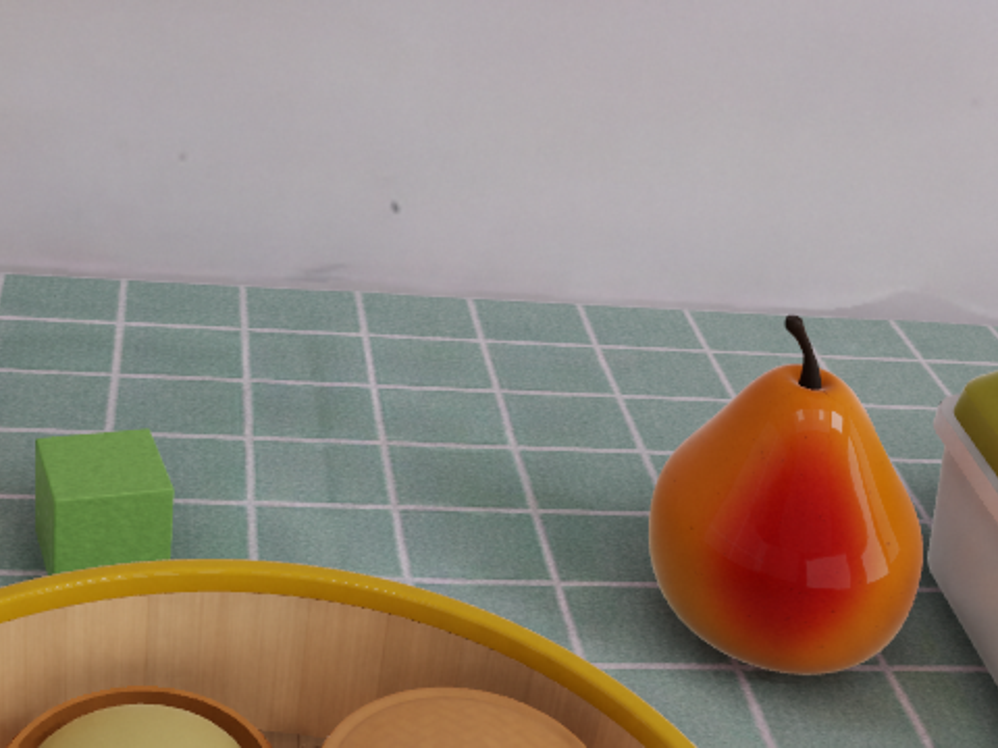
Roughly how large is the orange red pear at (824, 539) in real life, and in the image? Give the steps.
Physical size ~ 7.8 cm
Edge pixels: (695, 432), (909, 610)
Apparent size = sqrt((909 - 695)**2 + (610 - 432)**2) = 278 px
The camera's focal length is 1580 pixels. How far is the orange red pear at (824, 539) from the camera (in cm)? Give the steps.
Depth = focal length * physical size / apparent size = 1580 * 7.8 / 278 = 44.3 cm
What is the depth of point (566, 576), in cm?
49.4
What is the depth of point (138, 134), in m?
0.613
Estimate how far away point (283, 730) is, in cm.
38.9
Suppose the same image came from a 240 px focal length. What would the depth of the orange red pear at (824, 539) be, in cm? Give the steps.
Depth = focal length * physical size / apparent size = 240 * 7.8 / 278 = 6.7 cm
